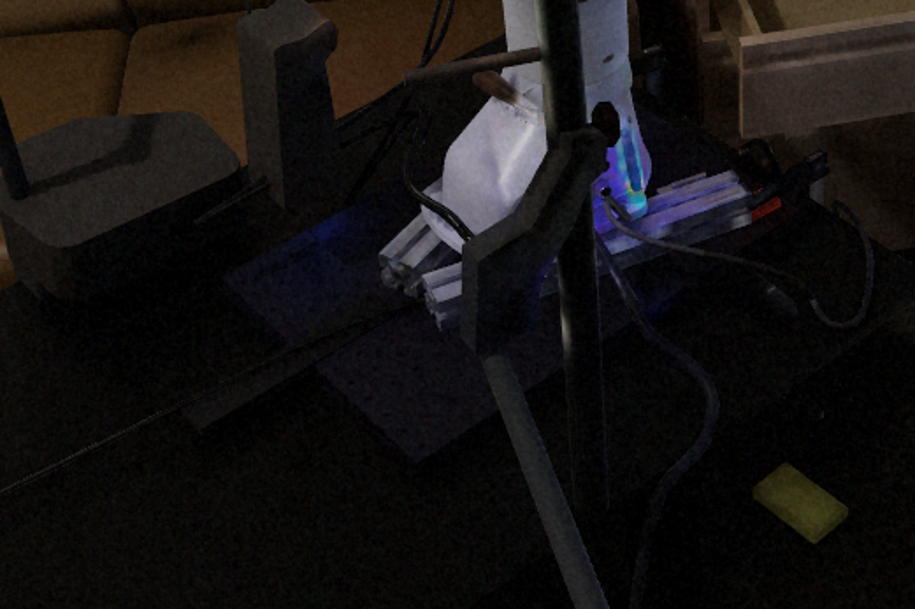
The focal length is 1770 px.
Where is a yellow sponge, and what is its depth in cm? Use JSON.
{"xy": [787, 499], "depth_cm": 235.7}
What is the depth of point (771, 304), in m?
1.63
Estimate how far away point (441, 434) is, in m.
1.49
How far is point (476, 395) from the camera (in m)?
1.52
